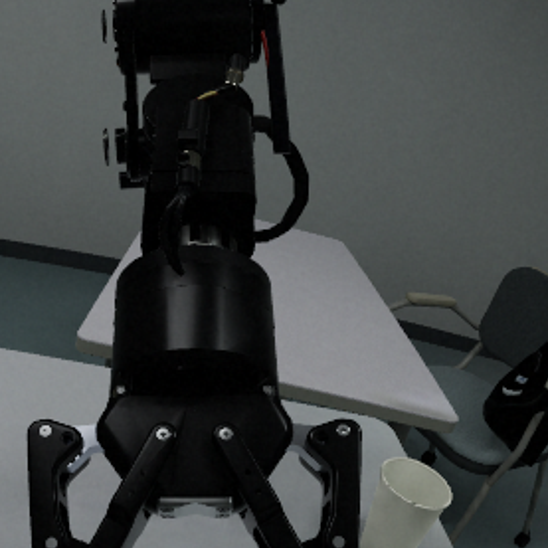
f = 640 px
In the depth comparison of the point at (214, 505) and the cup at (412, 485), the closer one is the point at (214, 505).
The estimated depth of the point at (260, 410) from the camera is 26.2cm.
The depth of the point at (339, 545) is 23.1cm.
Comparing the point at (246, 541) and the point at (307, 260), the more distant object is the point at (307, 260).
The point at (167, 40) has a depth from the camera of 34.3cm.
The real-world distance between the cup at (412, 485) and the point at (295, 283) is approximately 85.8cm.
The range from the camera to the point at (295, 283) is 143.0cm.
